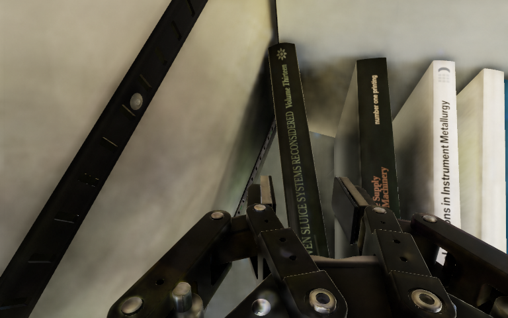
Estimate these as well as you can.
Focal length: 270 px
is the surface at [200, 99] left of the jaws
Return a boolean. true
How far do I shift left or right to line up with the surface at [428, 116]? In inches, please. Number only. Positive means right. +3.7
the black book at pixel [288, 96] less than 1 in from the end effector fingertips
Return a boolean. false
